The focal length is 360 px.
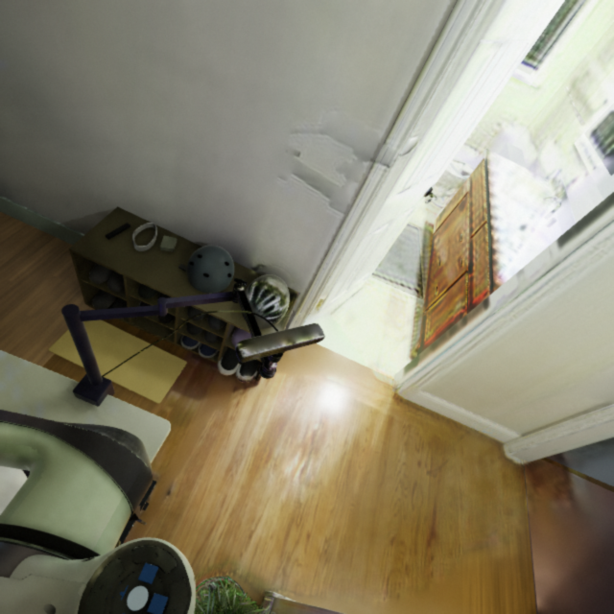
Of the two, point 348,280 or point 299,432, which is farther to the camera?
point 348,280

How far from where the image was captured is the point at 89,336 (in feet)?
6.046

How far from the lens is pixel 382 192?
1.451 meters

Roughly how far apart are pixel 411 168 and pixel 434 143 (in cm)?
12.9

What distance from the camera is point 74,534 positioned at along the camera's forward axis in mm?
281

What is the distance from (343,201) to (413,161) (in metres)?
0.338

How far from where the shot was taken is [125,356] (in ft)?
6.040

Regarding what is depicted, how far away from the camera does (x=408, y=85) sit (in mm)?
1050

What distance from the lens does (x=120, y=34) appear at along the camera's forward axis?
1187mm

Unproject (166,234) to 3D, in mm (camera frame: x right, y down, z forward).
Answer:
(-697, -359, 1783)

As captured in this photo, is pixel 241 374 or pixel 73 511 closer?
pixel 73 511

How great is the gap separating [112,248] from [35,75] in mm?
698

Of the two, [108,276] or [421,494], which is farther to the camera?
[421,494]

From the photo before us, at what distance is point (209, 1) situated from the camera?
1.047m

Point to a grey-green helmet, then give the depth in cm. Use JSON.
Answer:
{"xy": [213, 263], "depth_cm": 158.9}

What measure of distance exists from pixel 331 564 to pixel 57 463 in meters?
1.686

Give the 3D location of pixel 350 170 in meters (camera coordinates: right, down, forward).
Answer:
(0.156, -0.490, 1.288)

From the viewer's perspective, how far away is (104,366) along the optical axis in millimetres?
1782
